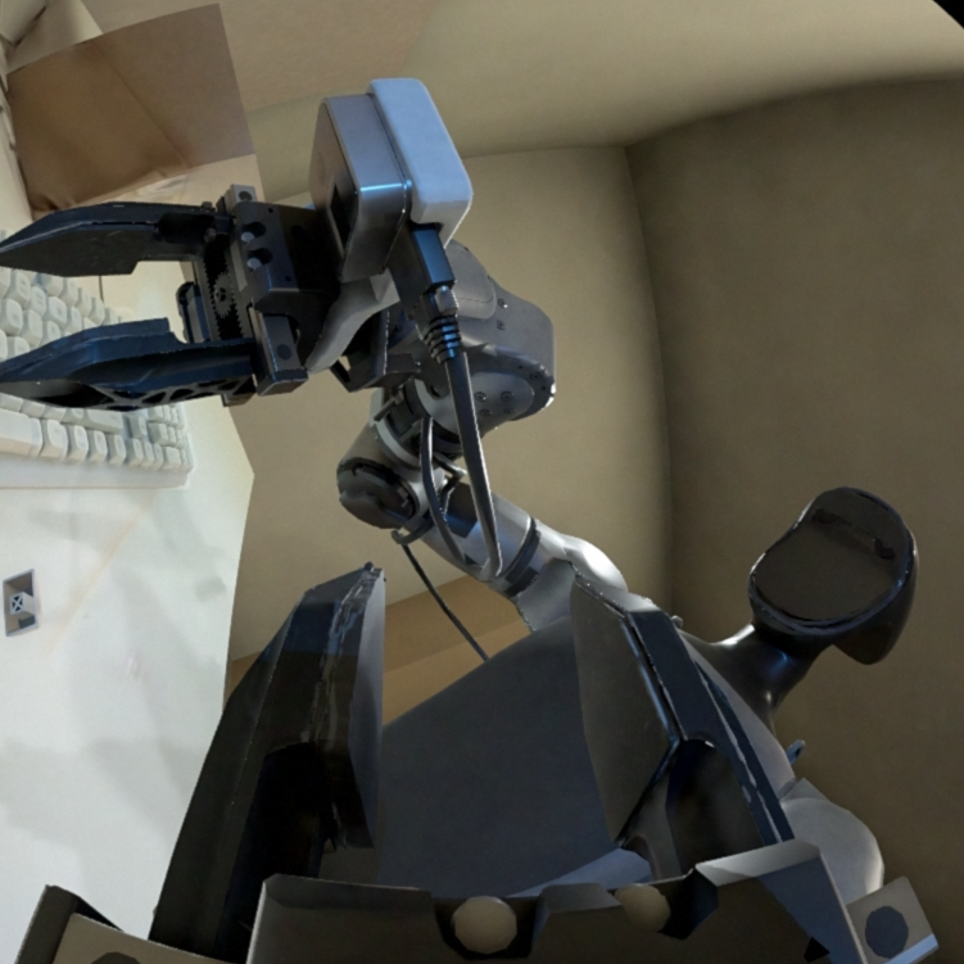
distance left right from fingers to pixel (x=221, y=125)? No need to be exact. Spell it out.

left by fourteen centimetres

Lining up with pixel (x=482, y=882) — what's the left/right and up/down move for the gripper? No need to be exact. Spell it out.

right by one centimetre, down by nineteen centimetres

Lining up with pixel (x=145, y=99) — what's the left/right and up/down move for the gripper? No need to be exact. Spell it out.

left by nineteen centimetres, up by twenty centimetres

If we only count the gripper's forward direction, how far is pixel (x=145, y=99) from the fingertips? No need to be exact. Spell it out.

twenty-one centimetres

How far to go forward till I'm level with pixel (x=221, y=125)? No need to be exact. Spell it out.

twenty-two centimetres

